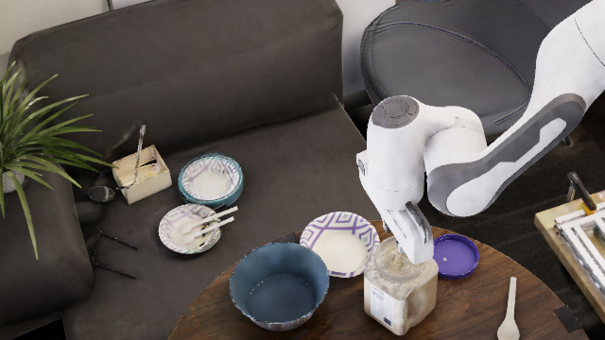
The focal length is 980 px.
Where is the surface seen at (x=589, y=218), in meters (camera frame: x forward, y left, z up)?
(2.103, -0.618, -0.105)

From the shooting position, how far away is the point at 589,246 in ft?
6.74

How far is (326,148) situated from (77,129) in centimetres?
74.9

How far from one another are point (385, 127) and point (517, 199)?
1.95m

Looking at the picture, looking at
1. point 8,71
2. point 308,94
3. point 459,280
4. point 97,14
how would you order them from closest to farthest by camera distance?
point 459,280, point 8,71, point 97,14, point 308,94

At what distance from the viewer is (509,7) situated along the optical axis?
3231 mm

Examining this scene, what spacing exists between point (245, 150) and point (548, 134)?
1.63m

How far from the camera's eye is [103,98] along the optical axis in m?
2.69

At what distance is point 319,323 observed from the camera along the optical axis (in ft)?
5.65

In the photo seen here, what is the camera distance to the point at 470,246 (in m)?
1.81

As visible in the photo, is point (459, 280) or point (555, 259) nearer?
point (459, 280)

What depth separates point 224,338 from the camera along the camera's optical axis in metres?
1.71

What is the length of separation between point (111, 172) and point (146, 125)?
0.582 feet

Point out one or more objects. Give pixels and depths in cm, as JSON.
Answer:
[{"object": "green potted plant", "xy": [16, 173], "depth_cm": 253.5}, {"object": "box", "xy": [147, 181], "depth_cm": 275.7}, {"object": "blue bowl", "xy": [276, 285], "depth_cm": 177.9}, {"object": "paper bowl", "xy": [179, 212], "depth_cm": 271.1}]

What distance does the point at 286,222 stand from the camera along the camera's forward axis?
2.71 m

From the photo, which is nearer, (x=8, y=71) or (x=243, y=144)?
(x=8, y=71)

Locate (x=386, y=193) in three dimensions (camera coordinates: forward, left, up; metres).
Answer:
(1.504, -0.129, -0.036)

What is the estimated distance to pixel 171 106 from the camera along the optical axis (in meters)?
2.80
